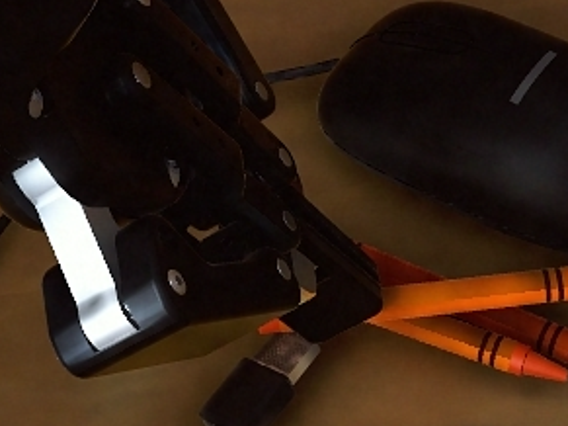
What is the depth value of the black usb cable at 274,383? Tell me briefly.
Approximately 421 millimeters.
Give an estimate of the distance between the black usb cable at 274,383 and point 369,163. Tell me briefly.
approx 80 millimeters
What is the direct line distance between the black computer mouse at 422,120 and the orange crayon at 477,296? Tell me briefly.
Straight line: 57 millimeters.
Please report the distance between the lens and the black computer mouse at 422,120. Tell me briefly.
About 460 millimeters.
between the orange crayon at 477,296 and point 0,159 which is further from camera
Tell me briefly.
The orange crayon at 477,296.
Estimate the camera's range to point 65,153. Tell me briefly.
Around 328 millimeters.
